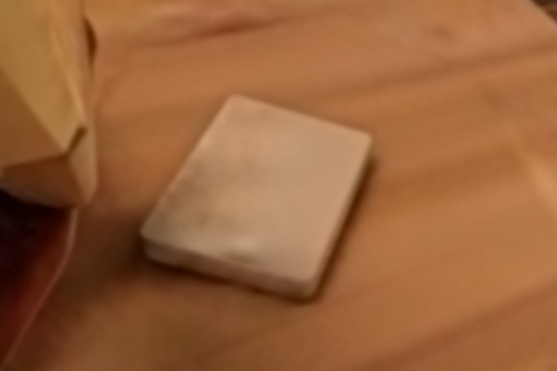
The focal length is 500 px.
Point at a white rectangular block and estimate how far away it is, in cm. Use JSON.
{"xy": [306, 169], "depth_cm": 23.0}
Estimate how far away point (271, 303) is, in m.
0.208
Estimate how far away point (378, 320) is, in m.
0.210
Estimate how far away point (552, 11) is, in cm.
131.0
